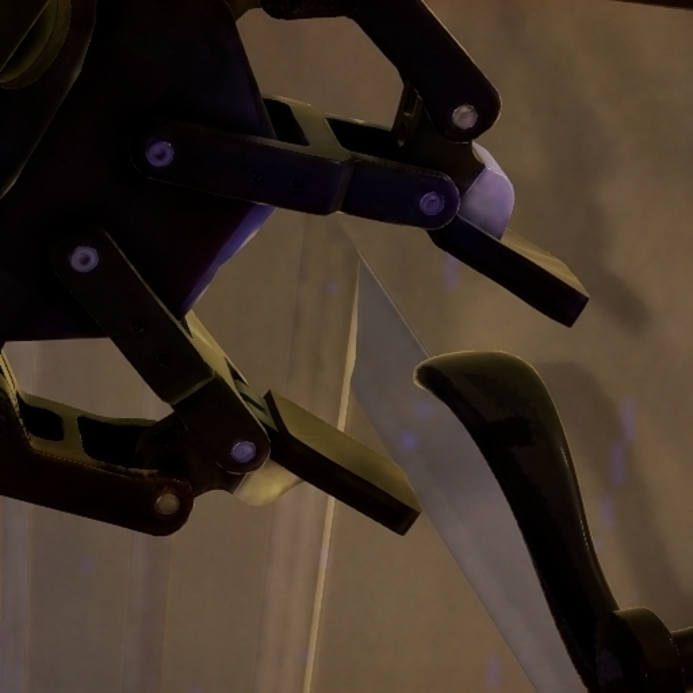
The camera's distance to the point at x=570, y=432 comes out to 59.9 cm.
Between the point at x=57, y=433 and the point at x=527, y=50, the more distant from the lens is the point at x=527, y=50.
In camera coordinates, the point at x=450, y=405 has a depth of 51.5 cm.
